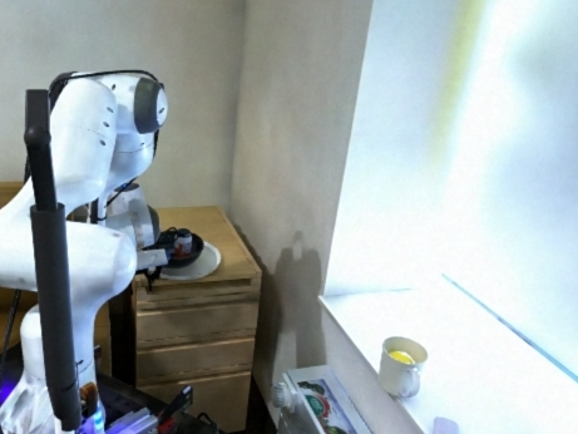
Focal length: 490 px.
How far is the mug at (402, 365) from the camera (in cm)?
99.6
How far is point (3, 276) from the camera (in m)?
0.710
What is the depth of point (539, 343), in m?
1.138
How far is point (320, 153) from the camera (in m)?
1.369
